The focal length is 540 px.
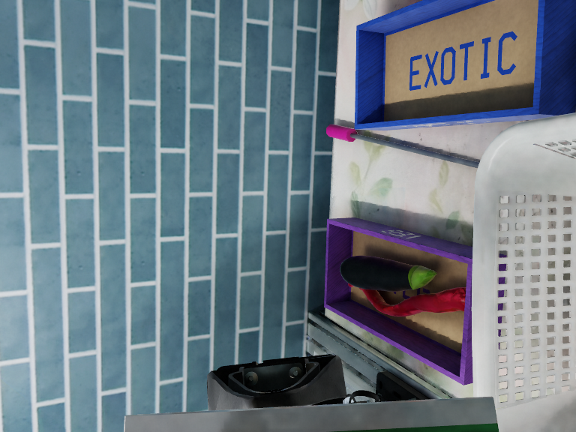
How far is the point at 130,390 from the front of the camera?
0.781 m

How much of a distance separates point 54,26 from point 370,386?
62.2 cm

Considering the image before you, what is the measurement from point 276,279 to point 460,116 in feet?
1.443

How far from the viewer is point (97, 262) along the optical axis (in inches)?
28.76

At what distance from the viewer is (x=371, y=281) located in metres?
0.653

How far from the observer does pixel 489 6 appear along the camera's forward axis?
52.0 cm

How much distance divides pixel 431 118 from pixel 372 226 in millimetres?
185

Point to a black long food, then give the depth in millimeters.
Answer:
(361, 277), 667 millimeters

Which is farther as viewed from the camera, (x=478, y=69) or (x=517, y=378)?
(x=478, y=69)

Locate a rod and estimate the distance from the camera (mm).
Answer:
(350, 136), 742 mm

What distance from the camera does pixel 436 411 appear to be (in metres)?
0.106

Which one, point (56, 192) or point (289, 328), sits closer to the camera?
point (56, 192)

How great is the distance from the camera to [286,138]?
2.718ft

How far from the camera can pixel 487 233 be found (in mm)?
409

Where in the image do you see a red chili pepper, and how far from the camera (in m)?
(423, 303), 0.592 m

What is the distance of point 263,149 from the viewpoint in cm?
81.4

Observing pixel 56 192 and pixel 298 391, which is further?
pixel 56 192

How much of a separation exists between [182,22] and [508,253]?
0.533 m

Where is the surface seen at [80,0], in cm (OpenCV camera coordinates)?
(-25.7, -26.8, 67.4)

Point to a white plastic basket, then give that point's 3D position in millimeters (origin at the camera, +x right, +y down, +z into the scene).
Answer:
[569, 409], at (226, 155, 426)

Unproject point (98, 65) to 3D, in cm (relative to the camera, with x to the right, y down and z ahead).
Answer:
(-24.2, -19.2, 69.4)
